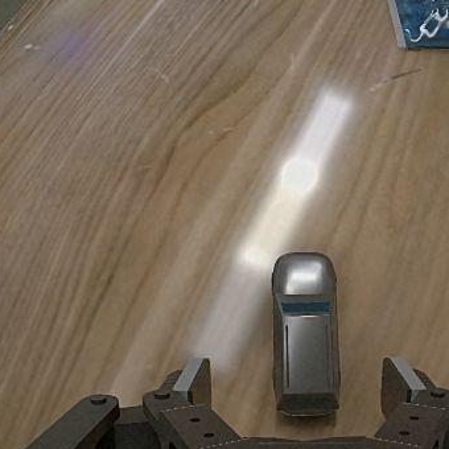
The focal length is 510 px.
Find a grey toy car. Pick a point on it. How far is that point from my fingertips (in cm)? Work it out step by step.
Where the fingertips would meet: at (296, 383), depth ≈ 18.9 cm
Grey toy car: at (301, 276), depth ≈ 22.7 cm
Forward = object depth − fingertip depth = 22.7 − 18.9 = 3.8 cm
Right of the fingertips ≈ 0.3 cm
Down from the fingertips ≈ -4.1 cm
Distance = √(forward² + right² + down²) = √(3.8² + 0.3² + (-4.1)²) = 5.6 cm
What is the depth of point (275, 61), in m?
0.280
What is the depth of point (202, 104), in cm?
27.2
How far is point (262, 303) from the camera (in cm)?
23.9
